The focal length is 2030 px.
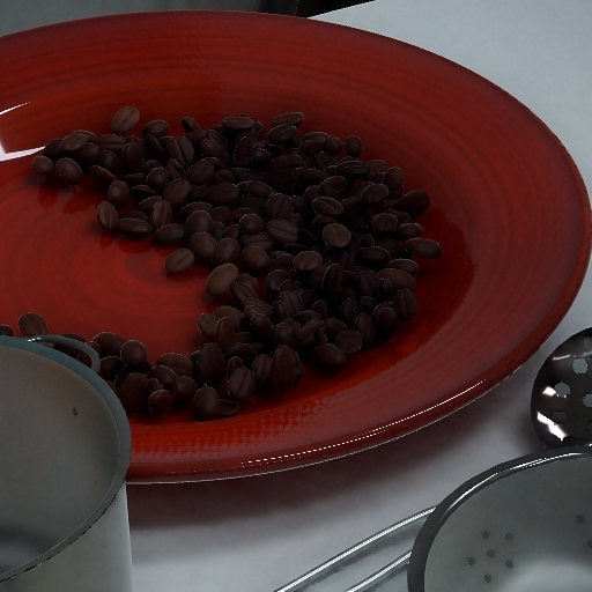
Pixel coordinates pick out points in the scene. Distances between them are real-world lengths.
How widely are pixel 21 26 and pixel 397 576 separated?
2.921 feet

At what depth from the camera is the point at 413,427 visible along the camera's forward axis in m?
0.540

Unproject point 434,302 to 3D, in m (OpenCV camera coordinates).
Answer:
(0.042, 0.002, 0.616)

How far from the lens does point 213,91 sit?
71.2cm

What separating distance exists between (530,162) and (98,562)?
9.79 inches

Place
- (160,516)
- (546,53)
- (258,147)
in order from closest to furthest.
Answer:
(160,516), (258,147), (546,53)

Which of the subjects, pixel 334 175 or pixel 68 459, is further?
pixel 334 175

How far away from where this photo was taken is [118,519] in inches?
18.32

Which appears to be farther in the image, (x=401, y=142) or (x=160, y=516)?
(x=401, y=142)

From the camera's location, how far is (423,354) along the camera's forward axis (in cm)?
57.7

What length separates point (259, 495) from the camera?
1.821 ft

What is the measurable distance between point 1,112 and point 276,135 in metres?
0.097

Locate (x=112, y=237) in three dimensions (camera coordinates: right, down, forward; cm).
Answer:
(-5.9, -1.9, 65.3)

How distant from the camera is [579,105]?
0.721 meters

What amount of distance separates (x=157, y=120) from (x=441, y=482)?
0.656ft

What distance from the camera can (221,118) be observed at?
27.89 inches

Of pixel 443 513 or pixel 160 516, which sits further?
pixel 160 516

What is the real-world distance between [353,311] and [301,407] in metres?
0.057

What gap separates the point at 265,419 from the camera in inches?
21.80

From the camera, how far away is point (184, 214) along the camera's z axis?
0.653 metres

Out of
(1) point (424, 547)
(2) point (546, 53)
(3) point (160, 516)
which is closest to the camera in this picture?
(1) point (424, 547)

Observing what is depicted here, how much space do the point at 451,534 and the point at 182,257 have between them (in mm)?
175

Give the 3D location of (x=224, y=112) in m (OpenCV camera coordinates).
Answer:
(-0.025, -0.064, 0.709)
